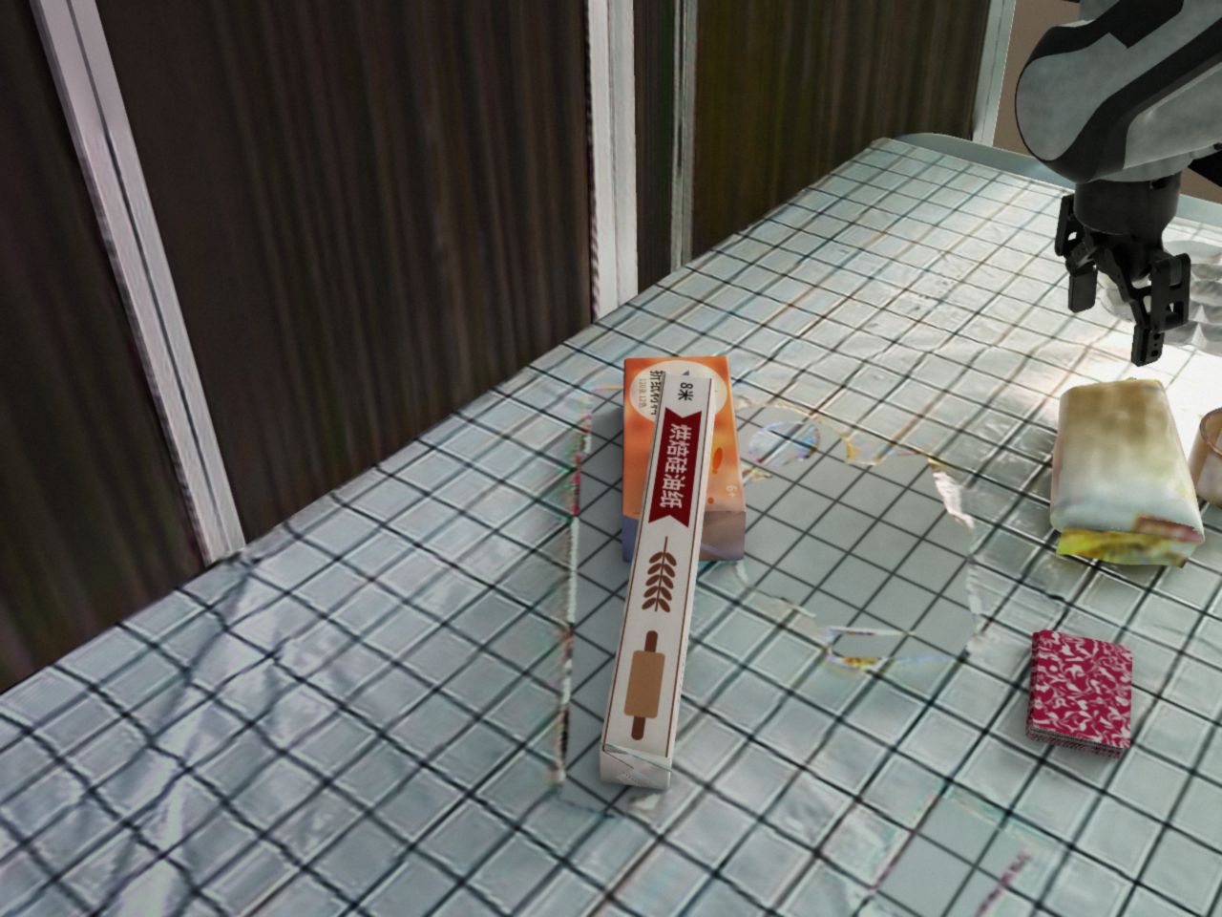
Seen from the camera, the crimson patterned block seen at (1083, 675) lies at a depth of 0.782m.
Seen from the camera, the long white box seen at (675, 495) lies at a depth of 0.838m.
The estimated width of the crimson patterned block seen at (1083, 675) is 0.061m.
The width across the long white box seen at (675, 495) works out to 0.045m.
